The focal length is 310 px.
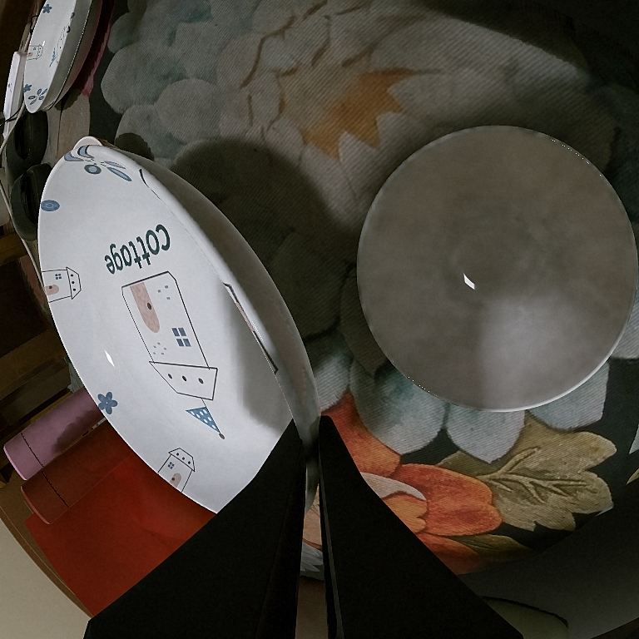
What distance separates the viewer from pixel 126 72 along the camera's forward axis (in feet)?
0.579

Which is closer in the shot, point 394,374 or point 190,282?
point 190,282

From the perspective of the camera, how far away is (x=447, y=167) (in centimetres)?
10.1

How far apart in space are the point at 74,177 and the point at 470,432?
0.253m

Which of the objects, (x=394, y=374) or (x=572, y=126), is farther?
(x=394, y=374)

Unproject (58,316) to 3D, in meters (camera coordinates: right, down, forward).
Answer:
(-0.160, -0.002, 0.145)

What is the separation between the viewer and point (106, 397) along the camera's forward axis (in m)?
0.169

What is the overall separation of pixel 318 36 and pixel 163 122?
134mm

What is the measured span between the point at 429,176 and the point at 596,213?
6.7 centimetres

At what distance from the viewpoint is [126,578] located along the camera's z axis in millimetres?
235

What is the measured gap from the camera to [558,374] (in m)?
0.104

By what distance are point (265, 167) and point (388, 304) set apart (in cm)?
11.0

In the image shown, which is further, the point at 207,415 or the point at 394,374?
the point at 394,374

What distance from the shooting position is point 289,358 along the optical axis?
6.7 cm

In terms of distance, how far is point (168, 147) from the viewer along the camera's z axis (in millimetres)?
191

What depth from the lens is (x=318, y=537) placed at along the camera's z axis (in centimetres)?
34.1

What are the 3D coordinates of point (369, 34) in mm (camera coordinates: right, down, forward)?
(25, -144, 110)
